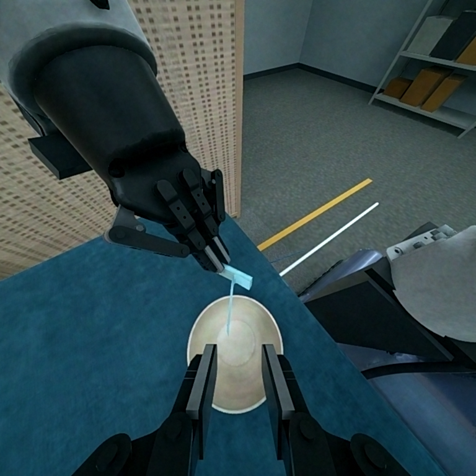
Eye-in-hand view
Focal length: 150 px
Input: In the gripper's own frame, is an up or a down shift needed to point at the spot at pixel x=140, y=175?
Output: up
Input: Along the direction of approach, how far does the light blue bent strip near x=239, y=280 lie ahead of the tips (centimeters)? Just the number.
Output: 8.4
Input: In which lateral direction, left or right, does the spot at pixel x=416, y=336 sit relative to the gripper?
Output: right
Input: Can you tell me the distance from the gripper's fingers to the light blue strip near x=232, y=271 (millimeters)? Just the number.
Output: 89
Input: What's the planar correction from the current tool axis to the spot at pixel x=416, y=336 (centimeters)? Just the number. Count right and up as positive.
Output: [29.8, -10.0]
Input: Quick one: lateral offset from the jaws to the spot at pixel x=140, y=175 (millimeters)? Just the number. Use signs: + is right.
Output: -73
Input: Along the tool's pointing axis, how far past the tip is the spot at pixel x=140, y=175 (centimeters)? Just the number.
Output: 3.0
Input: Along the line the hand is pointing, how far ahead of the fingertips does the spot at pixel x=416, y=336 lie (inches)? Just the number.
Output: 6.1
